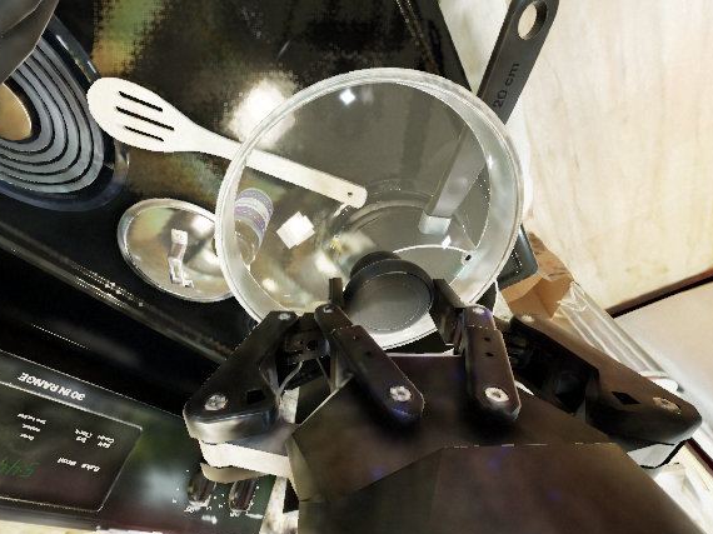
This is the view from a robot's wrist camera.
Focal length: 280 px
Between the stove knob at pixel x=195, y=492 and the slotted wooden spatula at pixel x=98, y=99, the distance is 503 mm.
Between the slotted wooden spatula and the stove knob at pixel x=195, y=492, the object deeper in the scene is the stove knob.
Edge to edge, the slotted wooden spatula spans 55 mm.
